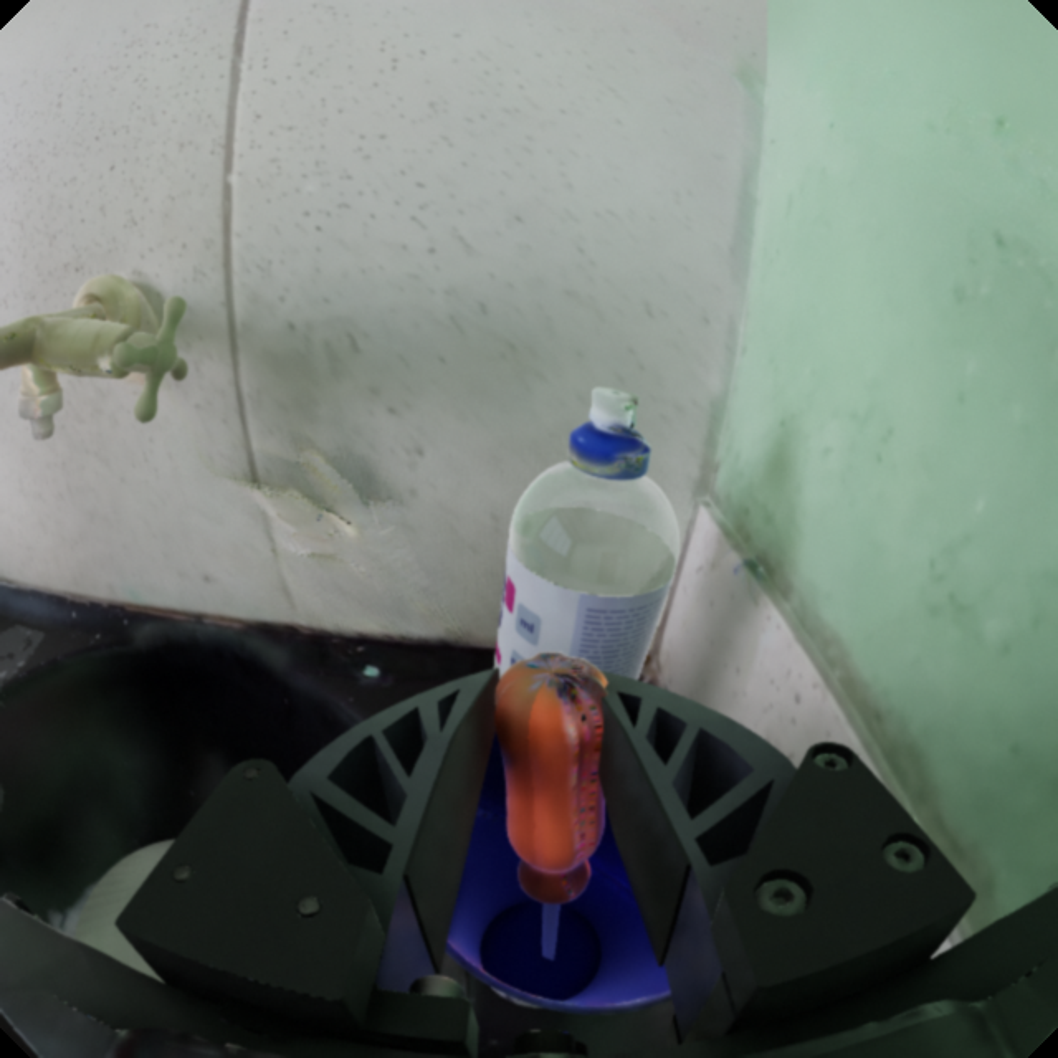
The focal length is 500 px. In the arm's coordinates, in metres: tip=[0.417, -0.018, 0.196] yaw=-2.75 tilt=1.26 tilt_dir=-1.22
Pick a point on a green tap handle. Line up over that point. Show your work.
Green tap handle: at (147, 359)
Where the gripper would land: (508, 910)
Offset right in the image ≈ -0.170 m
Offset up in the image ≈ 0.100 m
Image right, in the arm's axes = (cos(yaw), sin(yaw)) = (cos(-2.75), sin(-2.75)) = (-0.924, -0.382)
Image up, in the arm's axes = (-sin(yaw), cos(yaw)) = (0.382, -0.924)
Move = offset right · image right + offset up · image up = -0.170 · (-0.924, -0.382) + 0.100 · (0.382, -0.924) = (0.195, -0.027) m
Goal = tip + move = (0.417, -0.018) + (0.195, -0.027) = (0.612, -0.045) m
Distance to move = √(0.195² + (-0.027)²) = 0.197 m
Already lined up (within 0.02 m)? 0.197 ≥ 0.02, so no
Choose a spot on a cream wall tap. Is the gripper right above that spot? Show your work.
Cream wall tap: at (42, 349)
Where the gripper would land: (508, 910)
Offset right in the image ≈ -0.248 m
Offset up in the image ≈ 0.100 m
Image right, in the arm's axes = (cos(yaw), sin(yaw)) = (cos(-2.75), sin(-2.75)) = (-0.924, -0.382)
Image up, in the arm's axes = (-sin(yaw), cos(yaw)) = (0.382, -0.924)
Move = offset right · image right + offset up · image up = -0.248 · (-0.924, -0.382) + 0.100 · (0.382, -0.924) = (0.267, 0.002) m
Goal = tip + move = (0.417, -0.018) + (0.267, 0.002) = (0.684, -0.016) m
Distance to move = √(0.267² + 0.002²) = 0.267 m
Lined up (within 0.02 m)? 0.267 ≥ 0.02, so no
